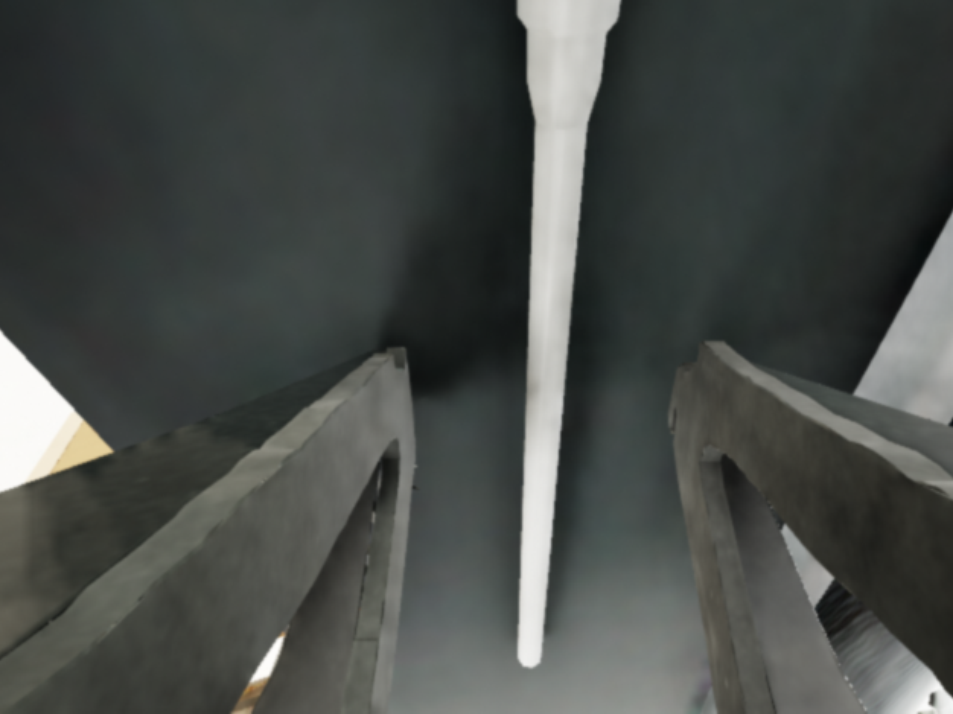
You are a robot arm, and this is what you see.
The lateral offset of pixel (888,309) from the gripper fingertips is 1.9 in right.
Of the two candidates, pixel (761,63) and pixel (632,440), the one nearest the TCP is pixel (632,440).
Projected onto the approach axis, the distance from the fingertips to pixel (888,309) comes to 0.5 in.
